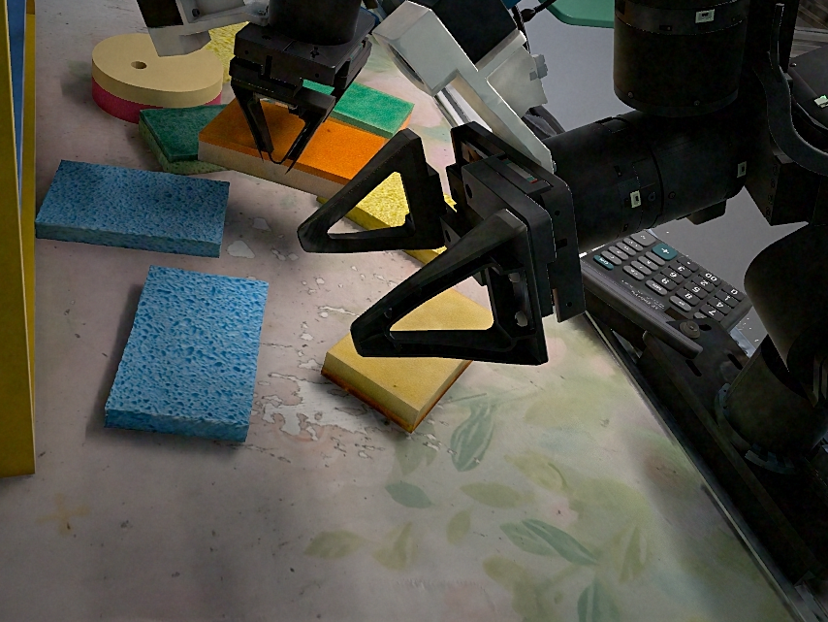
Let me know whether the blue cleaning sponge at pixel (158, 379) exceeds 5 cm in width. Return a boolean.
true
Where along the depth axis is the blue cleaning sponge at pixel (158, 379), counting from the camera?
Close to 45.2 cm.
